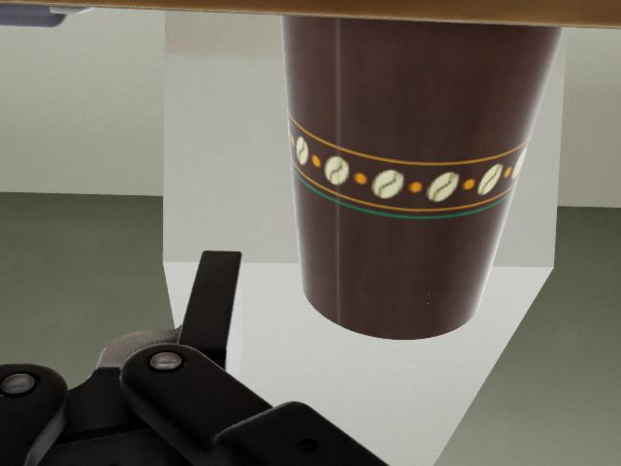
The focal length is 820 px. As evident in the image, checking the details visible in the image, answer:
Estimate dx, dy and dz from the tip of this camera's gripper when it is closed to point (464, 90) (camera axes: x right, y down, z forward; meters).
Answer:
(0.008, -0.044, 0.029)

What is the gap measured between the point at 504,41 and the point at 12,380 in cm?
13.8

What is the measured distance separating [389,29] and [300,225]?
7.6cm

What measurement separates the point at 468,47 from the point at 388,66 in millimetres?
19

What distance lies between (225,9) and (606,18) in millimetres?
75

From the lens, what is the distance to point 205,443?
0.317 feet

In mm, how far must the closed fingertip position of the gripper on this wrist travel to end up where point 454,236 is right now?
58

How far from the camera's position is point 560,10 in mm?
159

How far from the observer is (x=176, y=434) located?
0.101 m

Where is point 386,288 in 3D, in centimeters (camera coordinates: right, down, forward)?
(2.2, 1.6, 23.6)

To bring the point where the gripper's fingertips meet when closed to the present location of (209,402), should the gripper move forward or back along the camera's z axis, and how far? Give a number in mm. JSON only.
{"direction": "back", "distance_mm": 67}

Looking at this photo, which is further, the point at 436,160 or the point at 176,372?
the point at 436,160

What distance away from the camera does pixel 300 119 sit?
0.742 feet

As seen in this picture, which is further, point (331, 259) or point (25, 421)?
point (331, 259)

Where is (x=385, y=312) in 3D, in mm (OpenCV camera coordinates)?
(22, 23, 242)

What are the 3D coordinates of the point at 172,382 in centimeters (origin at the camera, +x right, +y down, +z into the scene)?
(-1.8, 1.9, 10.8)

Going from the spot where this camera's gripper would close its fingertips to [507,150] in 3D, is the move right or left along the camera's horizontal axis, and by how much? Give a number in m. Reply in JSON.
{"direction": "right", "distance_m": 0.023}

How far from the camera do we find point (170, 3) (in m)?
0.156

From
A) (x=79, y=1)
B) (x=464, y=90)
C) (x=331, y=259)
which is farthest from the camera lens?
(x=331, y=259)

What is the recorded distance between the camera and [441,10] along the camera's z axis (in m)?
0.158

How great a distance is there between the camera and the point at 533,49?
20.1cm

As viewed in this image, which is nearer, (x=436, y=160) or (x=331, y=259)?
(x=436, y=160)

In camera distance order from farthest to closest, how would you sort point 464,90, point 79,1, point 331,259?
point 331,259, point 464,90, point 79,1

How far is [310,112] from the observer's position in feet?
0.719

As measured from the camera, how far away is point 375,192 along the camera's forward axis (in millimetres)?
219

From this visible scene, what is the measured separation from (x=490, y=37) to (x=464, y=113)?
0.065 feet
